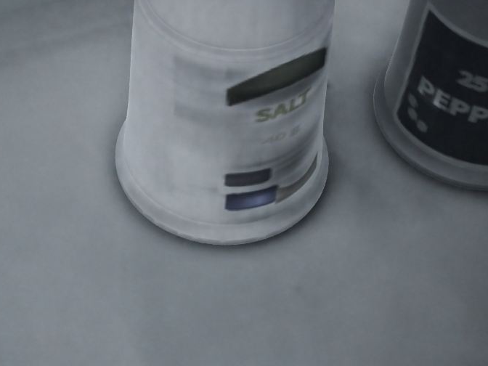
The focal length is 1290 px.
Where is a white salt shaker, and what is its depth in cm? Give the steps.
Position in the image: (259, 123)
Edge pixels: (129, 90), (325, 98)
Span in pixels = √((325 − 129)² + (98 − 90)²) = 196 px
True span ≈ 3.9 cm
Distance = focal length × true span / span in pixels = 1290 × 3.9 / 196 = 25.7 cm
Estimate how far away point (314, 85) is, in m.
0.25
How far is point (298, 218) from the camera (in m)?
0.27
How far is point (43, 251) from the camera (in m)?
0.27
